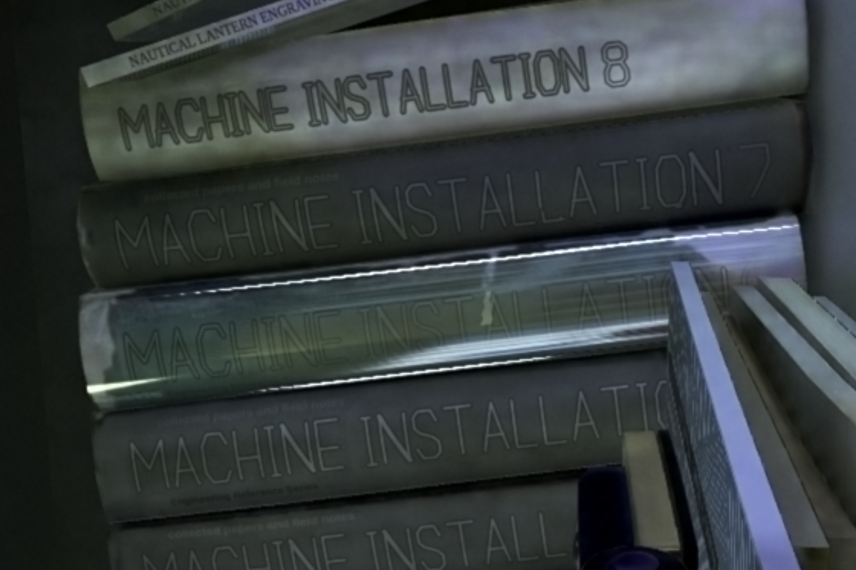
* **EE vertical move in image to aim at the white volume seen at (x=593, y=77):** up
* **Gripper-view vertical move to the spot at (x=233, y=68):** up
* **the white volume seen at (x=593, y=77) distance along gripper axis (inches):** 8.4
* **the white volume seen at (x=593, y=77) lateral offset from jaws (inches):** left 0.8
